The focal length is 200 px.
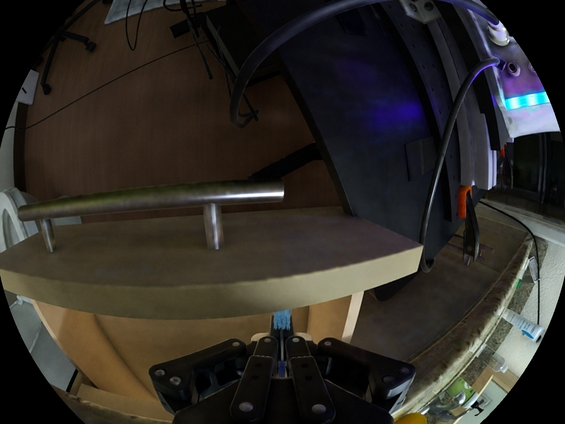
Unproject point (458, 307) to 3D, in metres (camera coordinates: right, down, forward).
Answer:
(0.258, 0.140, 0.186)

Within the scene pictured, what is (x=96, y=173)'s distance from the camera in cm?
62.1

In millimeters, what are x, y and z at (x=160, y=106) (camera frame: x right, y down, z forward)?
(-513, -444, 651)

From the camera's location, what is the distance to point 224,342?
0.313 feet

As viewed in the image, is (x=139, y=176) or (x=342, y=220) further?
(x=139, y=176)

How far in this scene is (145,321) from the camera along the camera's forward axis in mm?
153

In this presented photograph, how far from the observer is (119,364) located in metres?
0.145

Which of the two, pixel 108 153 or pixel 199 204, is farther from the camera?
pixel 108 153

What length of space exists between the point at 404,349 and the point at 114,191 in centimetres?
27.9

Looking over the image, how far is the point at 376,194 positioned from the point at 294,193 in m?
0.741

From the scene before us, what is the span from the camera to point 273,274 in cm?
7.3

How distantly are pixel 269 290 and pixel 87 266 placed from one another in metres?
0.092

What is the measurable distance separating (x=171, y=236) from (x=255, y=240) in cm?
5.4

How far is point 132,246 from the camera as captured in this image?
0.300 ft

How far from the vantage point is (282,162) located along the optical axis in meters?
0.788

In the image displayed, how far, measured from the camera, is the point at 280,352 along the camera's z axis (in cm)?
10.8

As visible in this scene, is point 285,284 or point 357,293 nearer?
point 285,284
